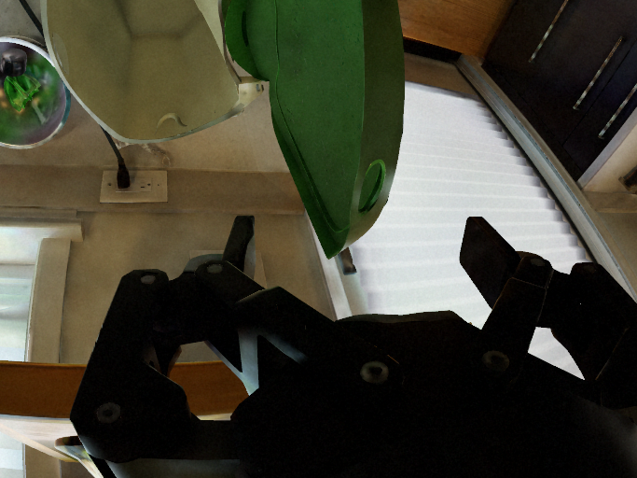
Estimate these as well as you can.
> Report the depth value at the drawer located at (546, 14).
Close to 51.7in.
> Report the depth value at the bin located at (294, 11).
Close to 11.4in.
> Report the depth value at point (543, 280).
Close to 4.3in.
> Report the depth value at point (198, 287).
Close to 4.3in.
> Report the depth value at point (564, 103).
Close to 52.0in.
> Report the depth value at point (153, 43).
Close to 20.0in.
